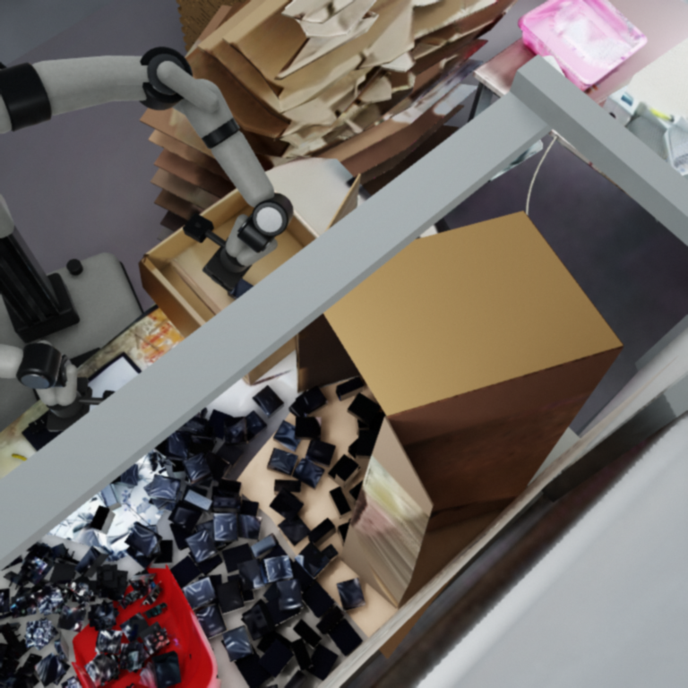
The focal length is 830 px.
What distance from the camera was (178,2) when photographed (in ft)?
8.759

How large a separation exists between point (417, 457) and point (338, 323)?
257 mm

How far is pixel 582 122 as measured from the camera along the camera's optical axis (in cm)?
88.7

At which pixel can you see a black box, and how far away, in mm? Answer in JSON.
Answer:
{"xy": [307, 423], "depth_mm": 1629}

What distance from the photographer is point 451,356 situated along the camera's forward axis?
1158 mm

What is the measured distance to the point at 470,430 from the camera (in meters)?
1.251

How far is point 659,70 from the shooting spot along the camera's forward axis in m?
1.874

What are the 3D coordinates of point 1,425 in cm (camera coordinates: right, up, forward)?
(-89.1, -21.3, 215.3)

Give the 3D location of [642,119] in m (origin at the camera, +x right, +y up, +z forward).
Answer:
(0.695, 0.522, 1.925)

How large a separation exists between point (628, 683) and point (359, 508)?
1.009 metres

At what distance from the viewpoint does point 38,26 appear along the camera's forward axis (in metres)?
2.896

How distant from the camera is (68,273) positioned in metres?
2.323

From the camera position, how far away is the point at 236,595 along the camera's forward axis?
1505 millimetres

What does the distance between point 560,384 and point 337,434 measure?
57.8 cm

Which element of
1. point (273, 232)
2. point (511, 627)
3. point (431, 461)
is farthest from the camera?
point (273, 232)

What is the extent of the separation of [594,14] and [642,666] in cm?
205.5

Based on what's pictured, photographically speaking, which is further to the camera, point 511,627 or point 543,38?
point 543,38

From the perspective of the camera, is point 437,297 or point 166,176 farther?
point 166,176
